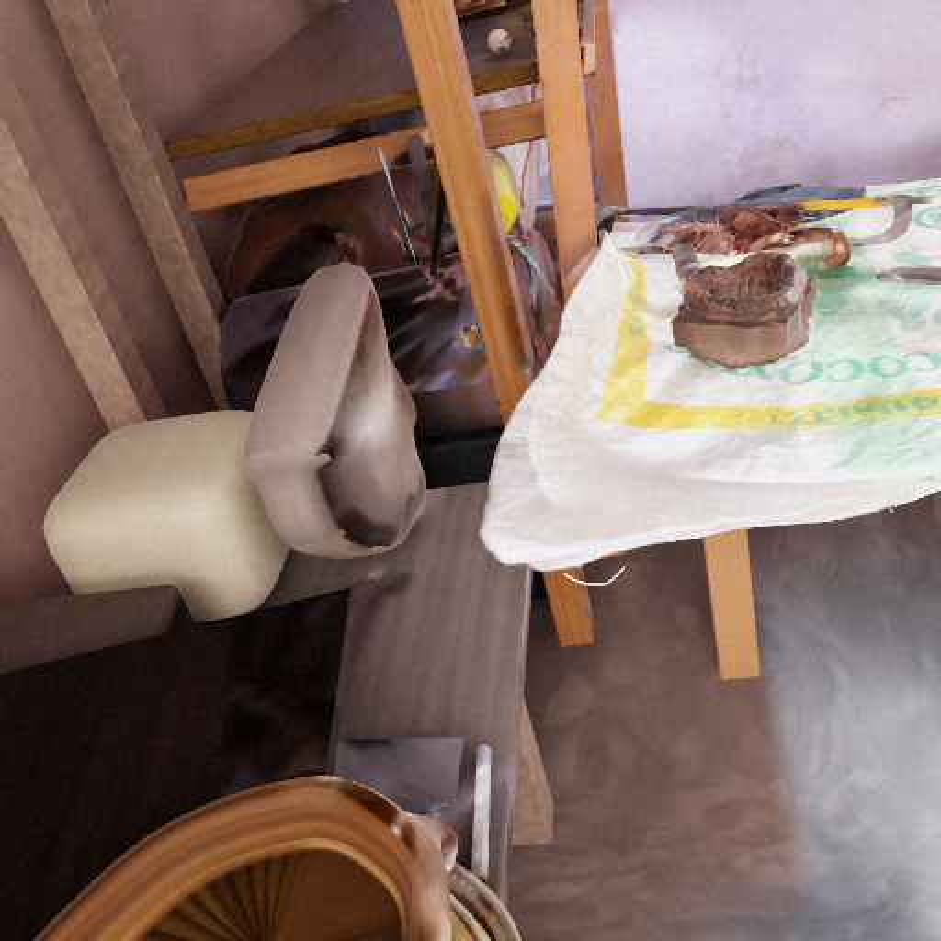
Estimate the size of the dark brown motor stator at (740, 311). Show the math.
Real size ≈ 14.7 cm
Edges: (671, 323), (817, 299)
Size in pixels = √((817 − 671)² + (323 − 299)²) = 148 px
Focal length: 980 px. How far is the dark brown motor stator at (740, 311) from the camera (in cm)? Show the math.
Distance = focal length × real size / size in pixels = 980 × 14.7 / 148 = 97.3 cm
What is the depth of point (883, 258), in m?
1.06
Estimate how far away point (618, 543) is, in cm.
64.2
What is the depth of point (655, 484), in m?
0.75
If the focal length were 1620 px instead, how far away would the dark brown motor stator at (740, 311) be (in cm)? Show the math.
Distance = focal length × real size / size in pixels = 1620 × 14.7 / 148 = 160.9 cm
